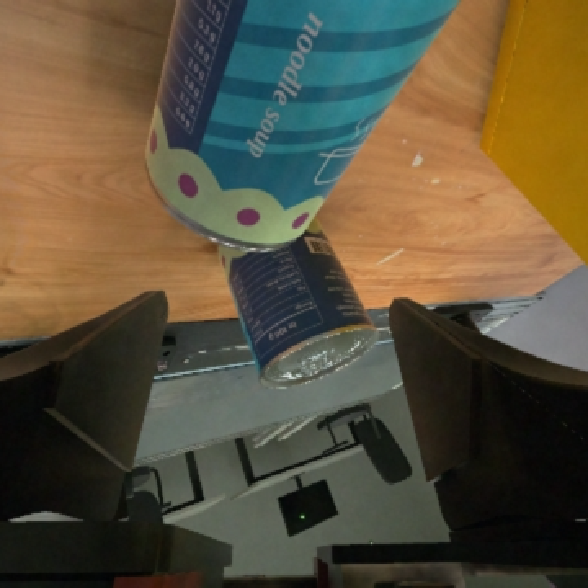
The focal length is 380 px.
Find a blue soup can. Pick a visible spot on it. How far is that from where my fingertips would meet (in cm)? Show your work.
Where the fingertips would meet: at (279, 292), depth ~ 14.2 cm
Blue soup can: at (291, 317), depth ~ 22.6 cm
Forward = object depth - fingertip depth = 22.6 - 14.2 = 8.4 cm
Right of the fingertips ~ 0.6 cm
Down from the fingertips ~ 1.5 cm
Straight-line distance = sqrt(forward**2 + right**2 + down**2) = sqrt(8.4**2 + 0.6**2 + 1.5**2) = 8.6 cm
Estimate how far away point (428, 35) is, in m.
0.114
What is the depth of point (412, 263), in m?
0.448
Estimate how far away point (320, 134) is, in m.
0.126
